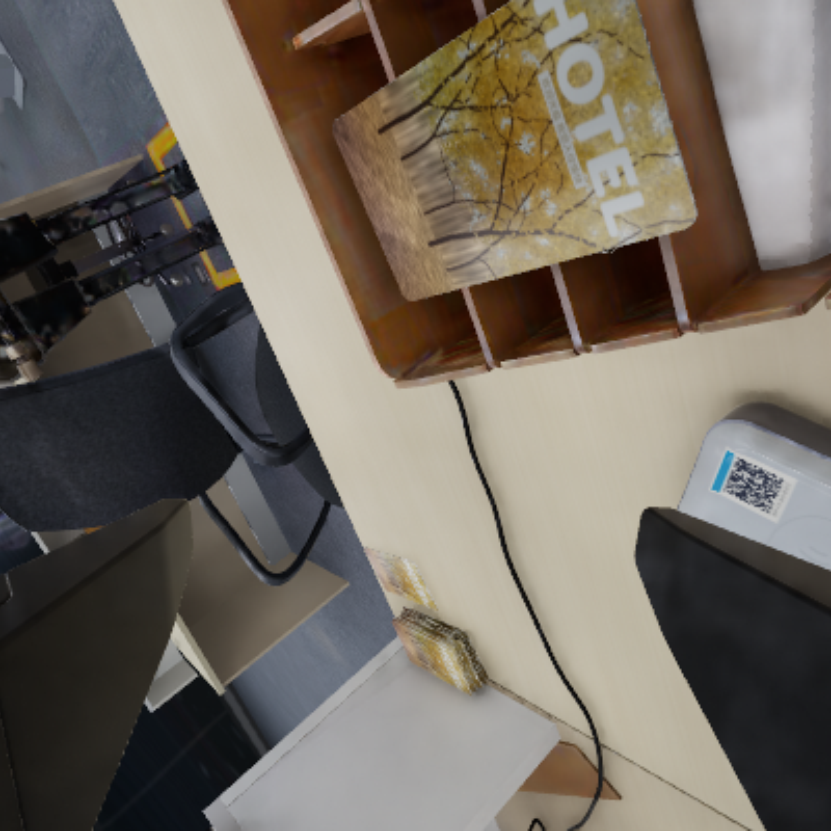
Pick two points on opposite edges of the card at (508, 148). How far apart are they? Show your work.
Physical size ≈ 5.4 cm
Endpoints: (473, 27), (542, 265)
Apparent size = √((542 - 473)² + (265 - 27)²) = 248 px
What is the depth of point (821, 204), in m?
0.153
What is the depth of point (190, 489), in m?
1.301
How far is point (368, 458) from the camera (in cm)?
54.7
